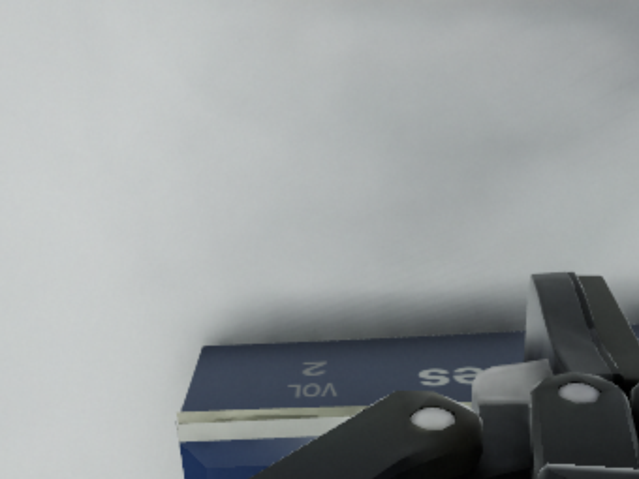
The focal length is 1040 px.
Query: Given point (170, 299) and point (333, 438), return the one closer to the camera.
Result: point (333, 438)
Query: Which of the two, point (224, 76) or point (72, 468), is further from the camera?
Result: point (72, 468)
Query: i need the depth for point (600, 183)
Round it.
Result: around 26 centimetres
Query: In this picture, how far from the camera is point (337, 340)? Round it.
Result: around 27 centimetres
